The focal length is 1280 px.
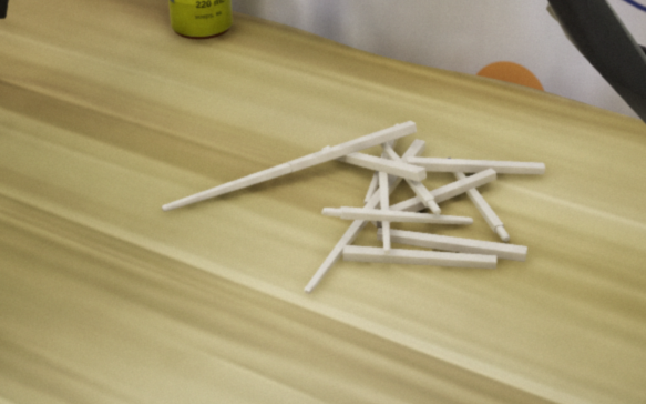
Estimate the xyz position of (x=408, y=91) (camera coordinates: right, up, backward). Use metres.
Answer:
(0.059, 0.077, -0.888)

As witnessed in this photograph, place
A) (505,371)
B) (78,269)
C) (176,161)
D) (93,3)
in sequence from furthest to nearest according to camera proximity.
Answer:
1. (93,3)
2. (176,161)
3. (78,269)
4. (505,371)

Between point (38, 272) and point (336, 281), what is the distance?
16.7cm

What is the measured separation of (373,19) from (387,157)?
0.511 feet

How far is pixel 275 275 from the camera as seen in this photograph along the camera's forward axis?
71.1cm

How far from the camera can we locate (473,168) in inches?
30.98

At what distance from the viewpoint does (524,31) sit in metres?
0.872

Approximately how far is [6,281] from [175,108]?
20.9cm

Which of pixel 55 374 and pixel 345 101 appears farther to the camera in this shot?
pixel 345 101

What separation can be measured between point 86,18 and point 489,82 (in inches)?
12.65

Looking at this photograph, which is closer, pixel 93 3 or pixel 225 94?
pixel 225 94

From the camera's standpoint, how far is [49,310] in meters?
0.689

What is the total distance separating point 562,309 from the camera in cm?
68.3

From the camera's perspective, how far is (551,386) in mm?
631

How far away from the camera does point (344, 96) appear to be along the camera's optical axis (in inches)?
34.79

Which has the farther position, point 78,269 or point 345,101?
point 345,101

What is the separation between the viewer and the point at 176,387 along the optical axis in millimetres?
635

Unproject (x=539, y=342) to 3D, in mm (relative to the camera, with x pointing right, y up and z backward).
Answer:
(111, -72, -660)

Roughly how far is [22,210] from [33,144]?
0.077 meters

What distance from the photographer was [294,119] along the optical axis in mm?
858

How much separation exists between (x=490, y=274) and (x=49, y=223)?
26.1 cm

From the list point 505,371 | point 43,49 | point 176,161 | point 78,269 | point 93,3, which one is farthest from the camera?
point 93,3

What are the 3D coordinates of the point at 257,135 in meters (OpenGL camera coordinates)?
(-0.043, 0.043, -0.840)
